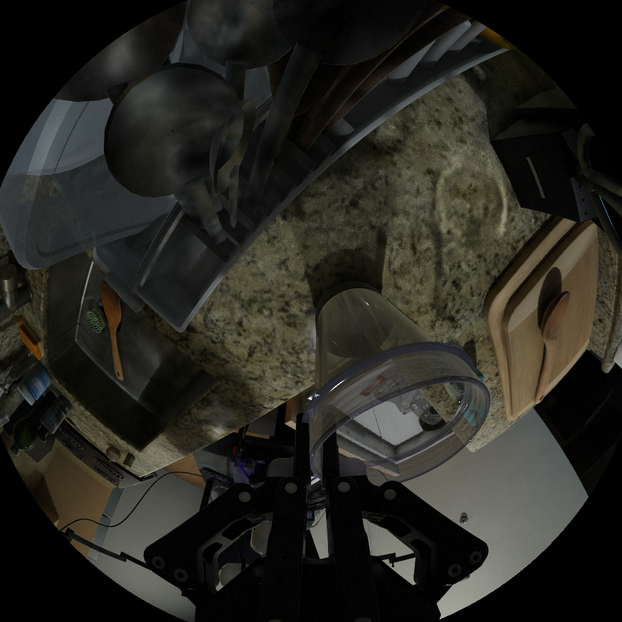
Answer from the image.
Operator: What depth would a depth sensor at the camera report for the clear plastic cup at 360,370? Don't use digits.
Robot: Nine centimetres.
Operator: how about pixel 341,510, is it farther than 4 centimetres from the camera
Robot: Yes.
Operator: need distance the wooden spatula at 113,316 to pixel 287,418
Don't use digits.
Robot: Forty-eight centimetres.
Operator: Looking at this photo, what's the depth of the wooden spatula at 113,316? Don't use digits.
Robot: Forty-two centimetres.
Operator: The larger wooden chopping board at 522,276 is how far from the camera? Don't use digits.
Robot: Twenty-one centimetres.
